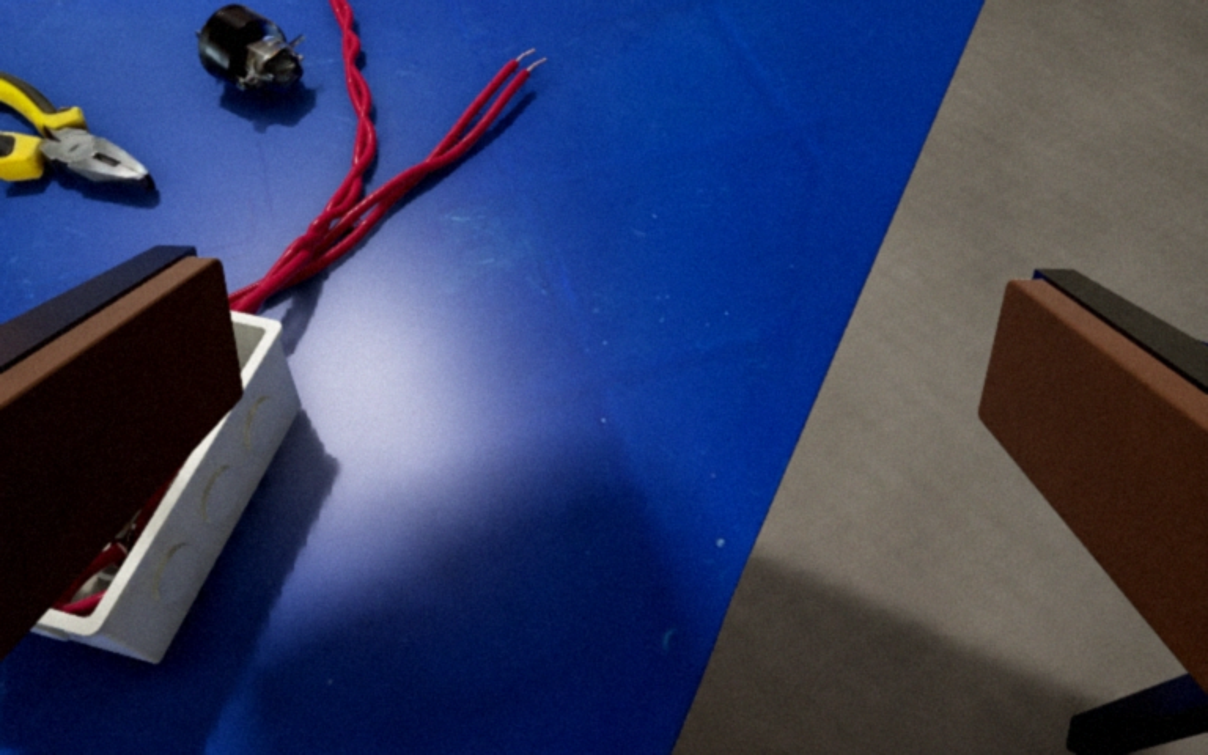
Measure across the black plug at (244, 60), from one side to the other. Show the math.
Physical size ≈ 3.6 cm
Edges: (232, 86), (265, 19)
Size in pixels = sqrt((265 - 232)^2 + (86 - 19)^2) = 75 px
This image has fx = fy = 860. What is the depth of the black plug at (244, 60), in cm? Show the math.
Distance from the camera = focal length * physical size / size in pixels = 860 * 3.6 / 75 = 41.3 cm
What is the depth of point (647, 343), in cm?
34.7
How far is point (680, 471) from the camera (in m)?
0.313
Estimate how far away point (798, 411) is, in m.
0.329
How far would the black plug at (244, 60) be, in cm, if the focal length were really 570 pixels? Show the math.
Distance from the camera = focal length * physical size / size in pixels = 570 * 3.6 / 75 = 27.4 cm
